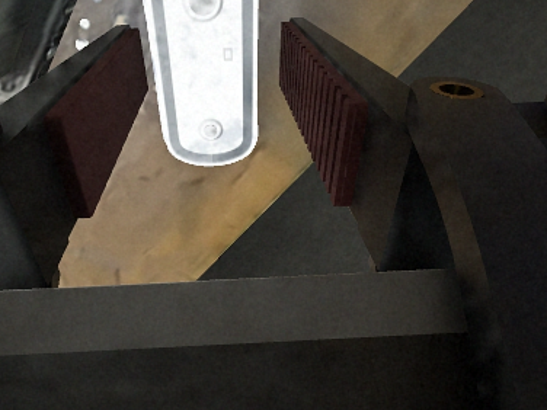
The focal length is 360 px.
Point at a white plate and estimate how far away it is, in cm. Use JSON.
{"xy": [188, 67], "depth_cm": 13.3}
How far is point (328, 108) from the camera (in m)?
0.069
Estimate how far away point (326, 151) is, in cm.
7.2
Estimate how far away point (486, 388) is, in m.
0.019
